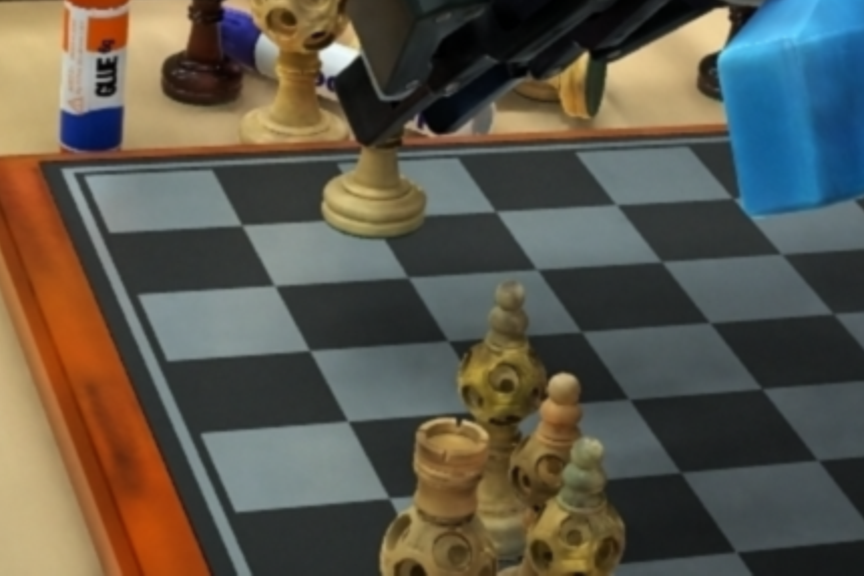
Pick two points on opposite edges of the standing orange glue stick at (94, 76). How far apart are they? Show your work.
Physical size ≈ 2.0 cm
Edges: (62, 75), (126, 78)
Size in pixels = √((126 − 62)² + (78 − 75)²) = 64 px
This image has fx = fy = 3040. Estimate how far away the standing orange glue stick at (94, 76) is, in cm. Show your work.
Distance from the camera = focal length × physical size / size in pixels = 3040 × 2.0 / 64 = 95.0 cm
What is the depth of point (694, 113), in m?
1.069
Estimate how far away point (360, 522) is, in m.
0.754
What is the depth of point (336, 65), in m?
1.034
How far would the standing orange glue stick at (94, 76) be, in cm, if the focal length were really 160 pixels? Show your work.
Distance from the camera = focal length × physical size / size in pixels = 160 × 2.0 / 64 = 5.0 cm
